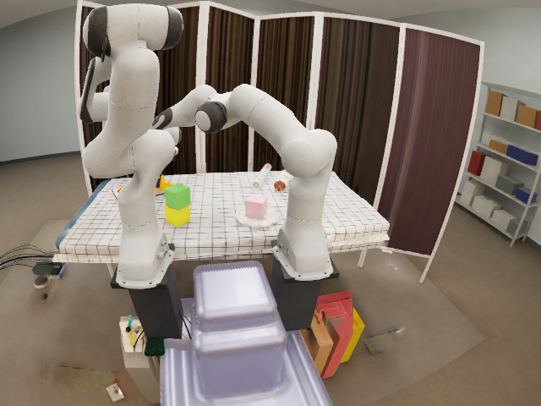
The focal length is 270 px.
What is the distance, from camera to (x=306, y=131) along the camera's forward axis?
0.667 meters

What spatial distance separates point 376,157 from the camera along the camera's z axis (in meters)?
1.638

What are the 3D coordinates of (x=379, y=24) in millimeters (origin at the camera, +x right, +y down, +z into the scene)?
(659, -1084, 1289)

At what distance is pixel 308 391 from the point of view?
0.733m

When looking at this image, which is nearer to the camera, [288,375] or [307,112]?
[288,375]

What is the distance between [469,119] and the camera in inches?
50.28

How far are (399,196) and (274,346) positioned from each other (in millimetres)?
1403

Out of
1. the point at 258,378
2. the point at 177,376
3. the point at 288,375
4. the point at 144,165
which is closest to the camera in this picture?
the point at 144,165

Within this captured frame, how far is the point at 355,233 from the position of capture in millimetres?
1056

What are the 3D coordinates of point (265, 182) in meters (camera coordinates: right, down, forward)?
(-0.025, -0.112, 1.446)

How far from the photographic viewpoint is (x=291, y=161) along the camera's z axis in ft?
2.091

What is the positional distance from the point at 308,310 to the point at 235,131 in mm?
1309

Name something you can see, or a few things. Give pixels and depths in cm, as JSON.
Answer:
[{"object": "white flower-shaped paint palette", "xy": [270, 219], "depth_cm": 106.1}, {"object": "plastic wrap roll", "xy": [259, 181], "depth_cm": 134.4}, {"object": "green block", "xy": [179, 195], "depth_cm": 93.2}, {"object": "table", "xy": [72, 224], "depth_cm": 91.2}, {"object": "pink cube", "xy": [252, 211], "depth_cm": 103.7}, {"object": "yellow cube", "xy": [177, 218], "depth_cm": 95.6}]

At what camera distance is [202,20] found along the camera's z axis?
1252mm

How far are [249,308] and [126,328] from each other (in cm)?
60.5

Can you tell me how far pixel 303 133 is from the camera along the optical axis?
0.659 meters

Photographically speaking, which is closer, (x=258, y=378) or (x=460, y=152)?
(x=258, y=378)

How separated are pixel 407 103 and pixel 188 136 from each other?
1.366 metres
